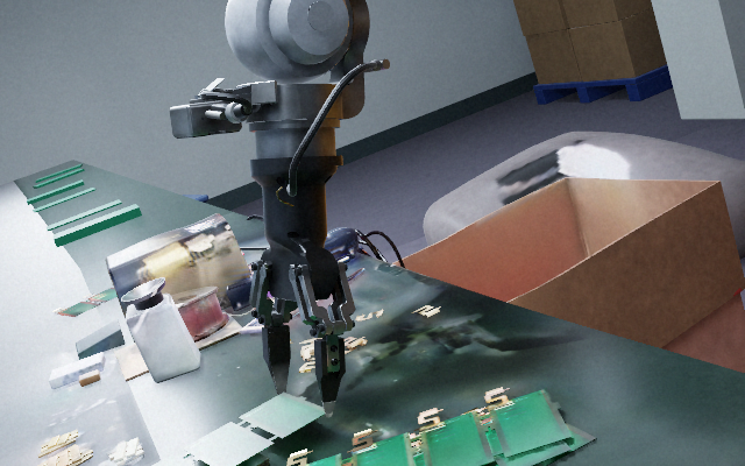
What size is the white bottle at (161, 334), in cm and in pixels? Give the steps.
Physical span ≈ 7.6 cm
Endpoints: (149, 308), (180, 374)
Span in the image = √((180 − 149)² + (374 − 308)²) = 73 px
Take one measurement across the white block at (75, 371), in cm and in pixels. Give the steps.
Physical span ≈ 6.6 cm
Endpoints: (48, 381), (105, 360)
Span in the image = √((105 − 48)² + (381 − 360)²) = 61 px
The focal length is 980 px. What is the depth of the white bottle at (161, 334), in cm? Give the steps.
Depth = focal length × physical span ÷ span in the image = 980 × 7.6 ÷ 73 = 102.0 cm
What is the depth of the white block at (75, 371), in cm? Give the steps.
Depth = focal length × physical span ÷ span in the image = 980 × 6.6 ÷ 61 = 106.0 cm
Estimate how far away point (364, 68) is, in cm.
71.8
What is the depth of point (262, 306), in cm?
79.7
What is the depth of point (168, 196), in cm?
238.1
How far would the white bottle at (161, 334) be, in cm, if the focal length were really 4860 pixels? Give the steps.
Depth = focal length × physical span ÷ span in the image = 4860 × 7.6 ÷ 73 = 506.0 cm
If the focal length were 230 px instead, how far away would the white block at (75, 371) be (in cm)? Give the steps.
Depth = focal length × physical span ÷ span in the image = 230 × 6.6 ÷ 61 = 24.9 cm
